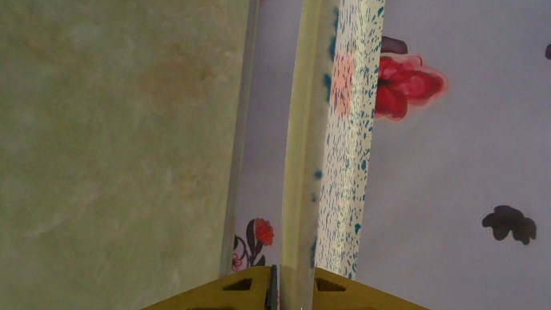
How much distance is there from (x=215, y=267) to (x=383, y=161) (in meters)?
0.198

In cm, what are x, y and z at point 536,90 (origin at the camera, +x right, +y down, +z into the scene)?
(23.8, -5.9, 35.8)

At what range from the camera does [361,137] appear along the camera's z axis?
0.917 feet

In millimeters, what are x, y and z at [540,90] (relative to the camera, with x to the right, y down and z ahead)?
(240, -59, 357)

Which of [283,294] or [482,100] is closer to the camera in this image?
[283,294]

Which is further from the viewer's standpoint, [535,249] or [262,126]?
[262,126]

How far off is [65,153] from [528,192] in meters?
0.373

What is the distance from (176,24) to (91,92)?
97 mm

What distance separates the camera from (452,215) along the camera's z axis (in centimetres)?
37.2

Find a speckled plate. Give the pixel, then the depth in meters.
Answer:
(327, 169), 0.131 meters

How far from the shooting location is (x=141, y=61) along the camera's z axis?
0.258 meters

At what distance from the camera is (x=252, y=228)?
0.439 meters

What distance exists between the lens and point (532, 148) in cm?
35.5

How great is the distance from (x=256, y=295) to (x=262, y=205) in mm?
366

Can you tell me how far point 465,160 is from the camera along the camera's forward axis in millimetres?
373

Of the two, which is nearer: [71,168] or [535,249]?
[71,168]

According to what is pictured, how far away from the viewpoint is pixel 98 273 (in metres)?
0.235

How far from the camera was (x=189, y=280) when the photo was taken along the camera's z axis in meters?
0.332
